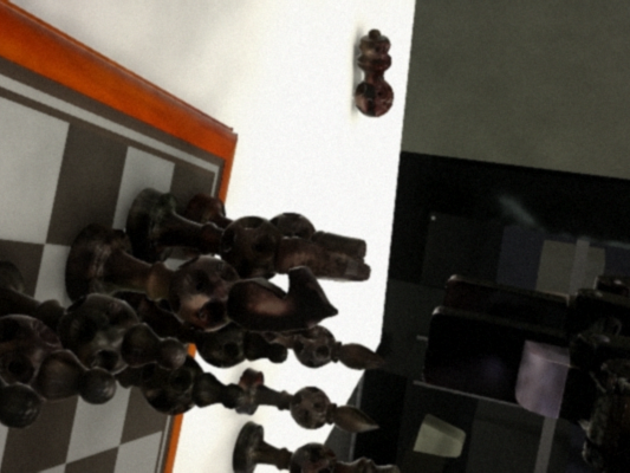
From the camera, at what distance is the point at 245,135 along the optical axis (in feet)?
1.469

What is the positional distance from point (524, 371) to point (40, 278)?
0.151 m

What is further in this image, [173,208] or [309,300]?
[173,208]

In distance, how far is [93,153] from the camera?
274 millimetres

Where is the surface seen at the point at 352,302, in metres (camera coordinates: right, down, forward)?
(0.036, 0.063, 0.778)

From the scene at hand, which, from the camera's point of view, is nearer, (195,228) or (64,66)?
(64,66)

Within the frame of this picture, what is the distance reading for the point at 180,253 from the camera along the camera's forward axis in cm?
35.2

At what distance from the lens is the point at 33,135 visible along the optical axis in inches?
9.50

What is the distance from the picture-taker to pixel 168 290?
0.266 m

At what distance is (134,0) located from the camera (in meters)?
0.316

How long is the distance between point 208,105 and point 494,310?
0.195m

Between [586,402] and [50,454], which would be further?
[50,454]

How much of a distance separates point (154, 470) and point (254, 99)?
0.205 m

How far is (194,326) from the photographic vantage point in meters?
0.270

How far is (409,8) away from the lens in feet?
2.591

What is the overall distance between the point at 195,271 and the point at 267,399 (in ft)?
0.863

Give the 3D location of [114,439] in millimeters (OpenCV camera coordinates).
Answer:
(-81, 81, 324)
